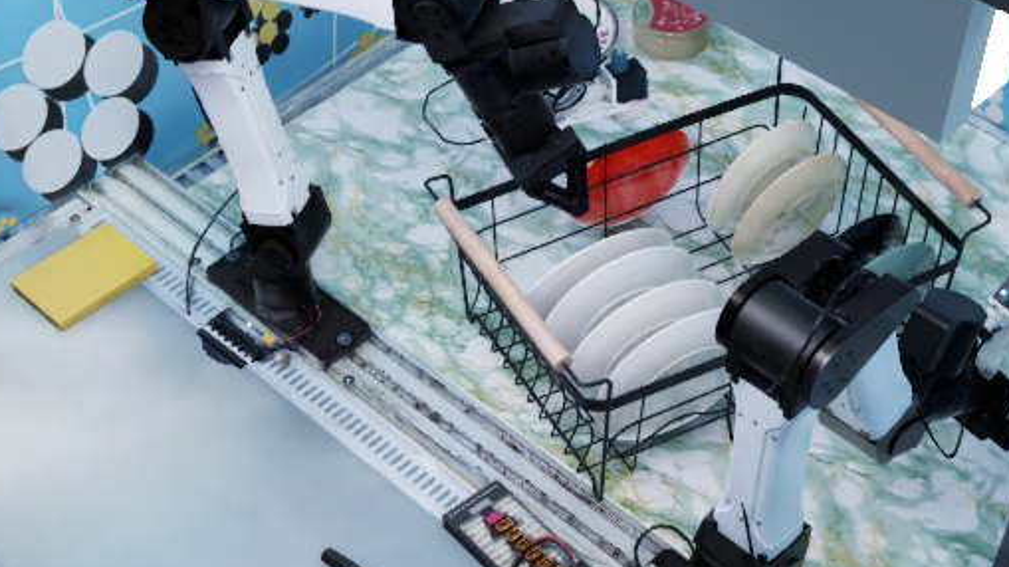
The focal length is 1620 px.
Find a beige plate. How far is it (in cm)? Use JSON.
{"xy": [782, 228], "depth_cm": 168.6}
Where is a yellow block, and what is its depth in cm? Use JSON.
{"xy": [80, 294], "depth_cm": 174.1}
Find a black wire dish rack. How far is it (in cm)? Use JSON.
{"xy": [916, 145], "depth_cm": 158.4}
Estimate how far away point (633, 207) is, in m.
1.770
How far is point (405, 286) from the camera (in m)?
1.762
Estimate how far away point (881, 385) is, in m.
1.310
